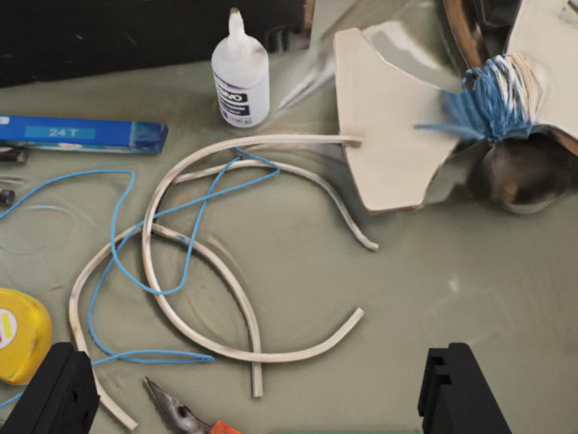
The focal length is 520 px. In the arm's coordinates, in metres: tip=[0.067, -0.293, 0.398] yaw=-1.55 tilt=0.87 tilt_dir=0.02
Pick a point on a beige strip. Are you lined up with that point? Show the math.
Beige strip: pixel (212, 256)
Spot straight below the gripper: (283, 384)
Error right in the image: about -0.066 m
Error up in the image: about 0.113 m
Image right, in the arm's axes = (cos(yaw), sin(yaw)) = (cos(-1.55), sin(-1.55)) = (0.021, -1.000)
Image up, in the arm's axes = (-sin(yaw), cos(yaw)) = (1.000, 0.021)
Move = error right * image right + error up * image up = -0.066 * (0.021, -1.000) + 0.113 * (1.000, 0.021) = (0.112, 0.068) m
Goal = tip + move = (0.067, -0.293) + (0.112, 0.068) = (0.179, -0.225) m
Distance to move = sqrt(0.112^2 + 0.068^2) = 0.131 m
Lined up (within 0.02 m)? 0.131 >= 0.02, so no
